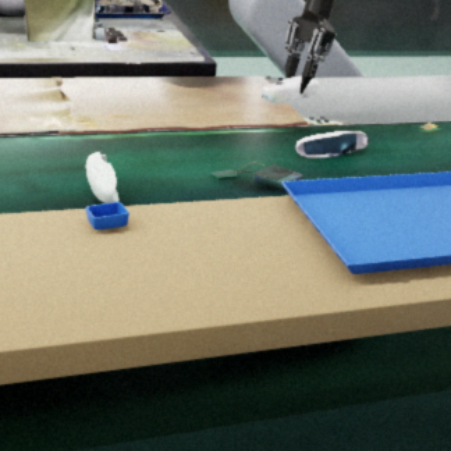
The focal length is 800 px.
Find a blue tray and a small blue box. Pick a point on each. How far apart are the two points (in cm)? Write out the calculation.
Blue tray: pixel (407, 228), depth ≈ 114.1 cm
Small blue box: pixel (114, 210), depth ≈ 109.3 cm
Difference across the image ≈ 40.5 cm
Depth difference = 114.1 - 109.3 = 4.8 cm
Distance = √(difference across the image² + depth difference²) = √(40.5² + 4.8²) = 40.8 cm
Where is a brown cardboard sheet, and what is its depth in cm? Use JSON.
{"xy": [167, 102], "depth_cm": 153.6}
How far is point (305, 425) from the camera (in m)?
1.809
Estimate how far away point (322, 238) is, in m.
1.098
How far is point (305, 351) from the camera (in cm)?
205.8
